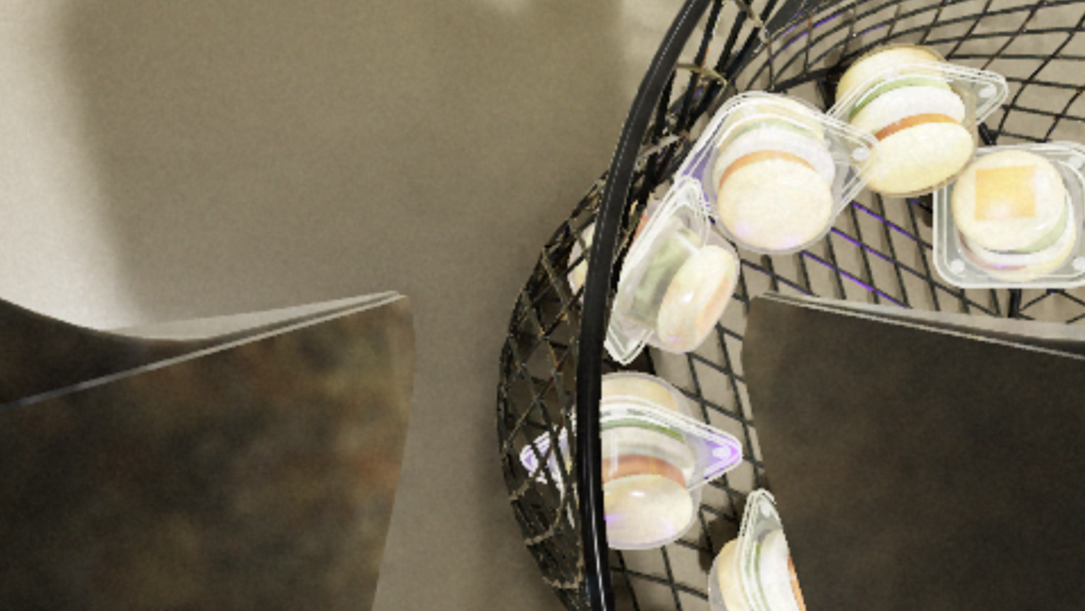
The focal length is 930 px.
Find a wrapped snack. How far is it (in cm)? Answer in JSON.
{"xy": [1011, 210], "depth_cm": 20.9}
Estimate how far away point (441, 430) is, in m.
0.198
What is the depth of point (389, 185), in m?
0.196
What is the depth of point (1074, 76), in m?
0.255
